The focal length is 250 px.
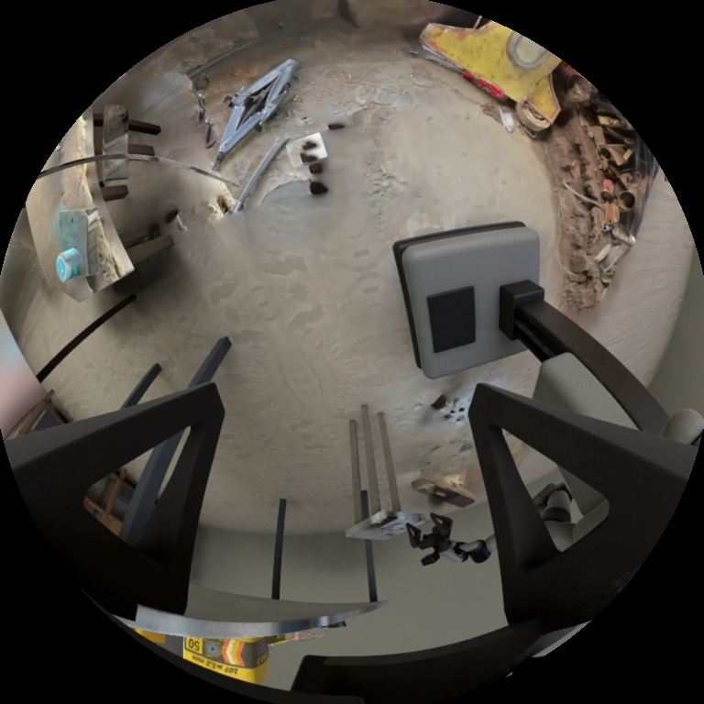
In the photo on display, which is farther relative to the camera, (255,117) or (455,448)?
(455,448)

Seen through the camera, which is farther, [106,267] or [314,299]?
[314,299]

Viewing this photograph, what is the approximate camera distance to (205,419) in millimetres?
68

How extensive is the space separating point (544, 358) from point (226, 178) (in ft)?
3.463

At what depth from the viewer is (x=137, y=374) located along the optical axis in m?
1.012

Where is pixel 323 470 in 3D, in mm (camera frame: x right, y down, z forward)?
(-192, 790, 1516)

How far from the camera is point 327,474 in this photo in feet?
5.078

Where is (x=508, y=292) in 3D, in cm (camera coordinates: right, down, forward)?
(44.9, -17.0, 60.2)

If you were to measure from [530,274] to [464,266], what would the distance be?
0.255 m

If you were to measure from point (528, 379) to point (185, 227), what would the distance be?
69.89 inches

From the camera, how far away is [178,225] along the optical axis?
646 millimetres

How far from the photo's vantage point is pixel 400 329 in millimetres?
950

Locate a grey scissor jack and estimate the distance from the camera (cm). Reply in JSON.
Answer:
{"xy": [238, 105], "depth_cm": 42.6}

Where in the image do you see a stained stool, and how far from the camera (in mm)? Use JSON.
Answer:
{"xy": [380, 522], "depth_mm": 679}

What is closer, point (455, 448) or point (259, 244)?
point (259, 244)

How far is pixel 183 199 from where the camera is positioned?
598mm

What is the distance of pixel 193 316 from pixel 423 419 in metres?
1.203

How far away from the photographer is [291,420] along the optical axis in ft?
3.987

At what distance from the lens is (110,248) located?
0.280 metres
